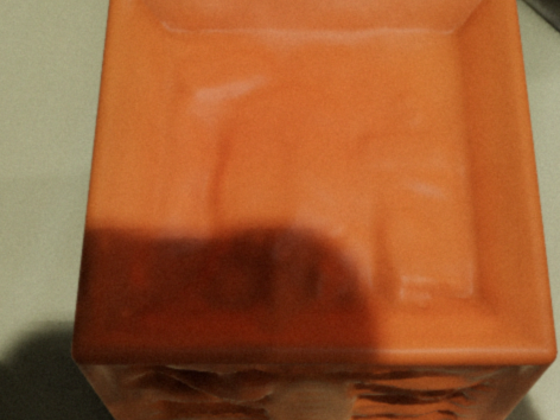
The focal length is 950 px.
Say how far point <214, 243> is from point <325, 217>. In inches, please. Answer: 0.5
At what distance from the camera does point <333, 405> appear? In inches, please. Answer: 4.9
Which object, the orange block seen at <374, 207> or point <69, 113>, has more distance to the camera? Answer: point <69, 113>
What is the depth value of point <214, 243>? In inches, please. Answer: 4.5
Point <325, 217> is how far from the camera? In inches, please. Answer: 4.4
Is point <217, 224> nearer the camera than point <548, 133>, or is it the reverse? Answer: point <217, 224>
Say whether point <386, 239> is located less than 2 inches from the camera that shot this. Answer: No
